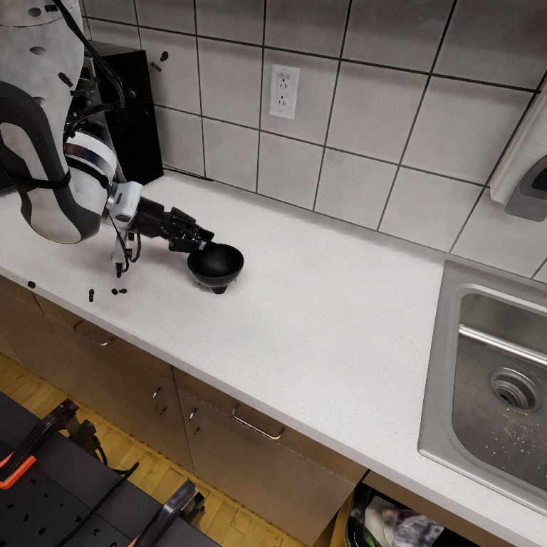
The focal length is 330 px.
lens-to-low door at pixel (233, 449) distance = 82.6 cm
range the black bowl at pixel (224, 269) to the spot at (348, 94) = 51.8 cm
the spot at (108, 193) range from camera = 53.5 cm
sensor-to-black bowl at pixel (224, 269) distance = 77.0 cm
the spot at (16, 293) distance to camera = 88.9 cm
distance from the low door at pixel (233, 449) to the spot at (294, 534) = 43.9 cm
the spot at (348, 94) camera distance = 79.9 cm
